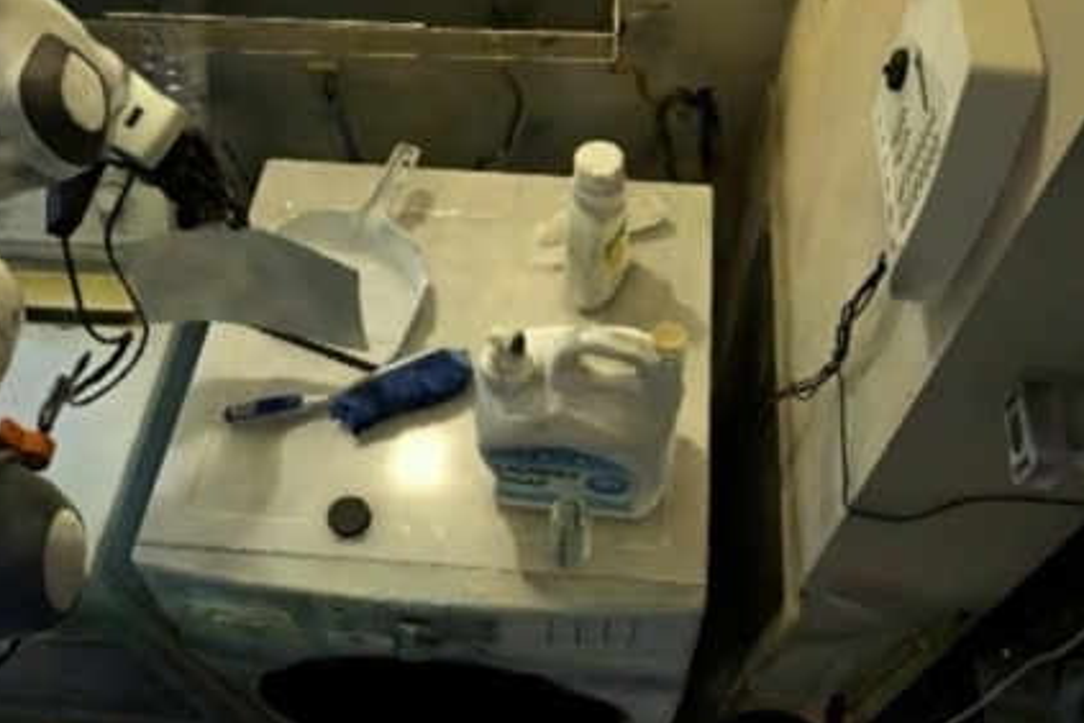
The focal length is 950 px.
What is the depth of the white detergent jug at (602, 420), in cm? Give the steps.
True span ~ 21.6 cm
Opposite edges: (476, 408), (675, 427)
Apparent span = sqrt((675 - 476)**2 + (427 - 408)**2) = 200 px
Depth = focal length * true span / apparent span = 950 * 21.6 / 200 = 102.6 cm
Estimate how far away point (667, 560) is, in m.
1.118
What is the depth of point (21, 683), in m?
1.587
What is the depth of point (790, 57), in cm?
147.6
